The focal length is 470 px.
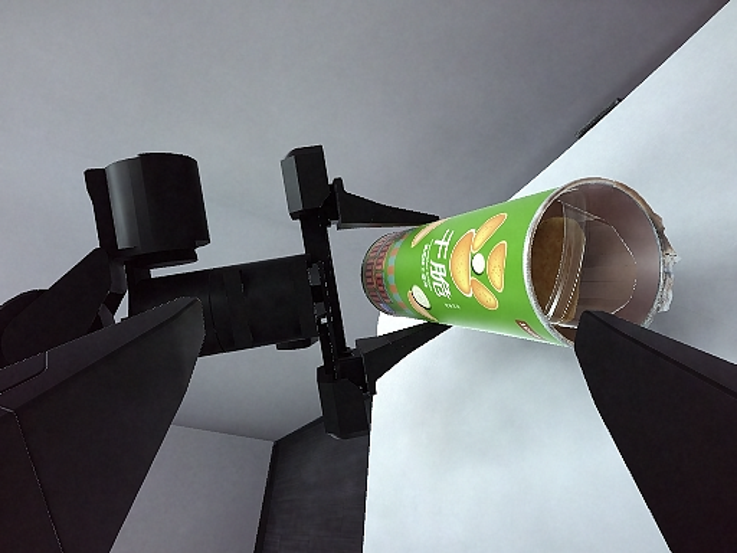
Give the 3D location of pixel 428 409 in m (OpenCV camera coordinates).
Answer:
(0.060, 0.133, 0.472)

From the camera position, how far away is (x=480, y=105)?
30.01 inches

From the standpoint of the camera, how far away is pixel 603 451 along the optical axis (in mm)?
278

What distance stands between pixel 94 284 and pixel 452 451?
311 millimetres

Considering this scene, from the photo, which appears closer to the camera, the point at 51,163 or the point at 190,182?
the point at 190,182

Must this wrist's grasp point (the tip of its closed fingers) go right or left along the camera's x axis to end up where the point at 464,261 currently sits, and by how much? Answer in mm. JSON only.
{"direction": "right", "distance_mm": 39}

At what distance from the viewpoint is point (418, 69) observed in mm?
715

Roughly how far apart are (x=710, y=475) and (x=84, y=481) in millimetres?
94

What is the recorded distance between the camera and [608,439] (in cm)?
27.7

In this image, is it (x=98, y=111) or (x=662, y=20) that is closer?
(x=662, y=20)

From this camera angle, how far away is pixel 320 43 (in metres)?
0.691

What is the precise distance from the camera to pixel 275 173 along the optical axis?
0.944 metres

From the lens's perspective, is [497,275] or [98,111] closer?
[497,275]

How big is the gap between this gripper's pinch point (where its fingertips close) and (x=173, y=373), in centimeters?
4.7

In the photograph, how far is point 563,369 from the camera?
1.063ft

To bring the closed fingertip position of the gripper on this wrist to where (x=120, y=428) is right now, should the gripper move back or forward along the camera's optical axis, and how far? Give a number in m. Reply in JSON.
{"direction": "back", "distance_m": 0.032}

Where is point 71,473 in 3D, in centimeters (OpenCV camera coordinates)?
(-4.2, 2.8, 6.6)

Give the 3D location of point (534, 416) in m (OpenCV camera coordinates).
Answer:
(0.119, 0.100, 0.336)

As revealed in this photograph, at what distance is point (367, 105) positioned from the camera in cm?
78.1

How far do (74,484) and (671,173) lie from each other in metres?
0.330

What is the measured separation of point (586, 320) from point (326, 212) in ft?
0.744

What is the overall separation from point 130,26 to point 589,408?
0.773 metres

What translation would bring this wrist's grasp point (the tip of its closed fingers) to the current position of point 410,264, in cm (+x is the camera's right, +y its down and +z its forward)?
(2.0, -1.9, 16.6)

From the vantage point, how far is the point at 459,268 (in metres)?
0.221

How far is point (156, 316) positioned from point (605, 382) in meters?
0.091

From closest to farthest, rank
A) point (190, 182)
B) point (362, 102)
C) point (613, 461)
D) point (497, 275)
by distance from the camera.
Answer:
point (497, 275)
point (613, 461)
point (190, 182)
point (362, 102)

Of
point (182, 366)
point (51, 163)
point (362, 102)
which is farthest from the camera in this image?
point (51, 163)
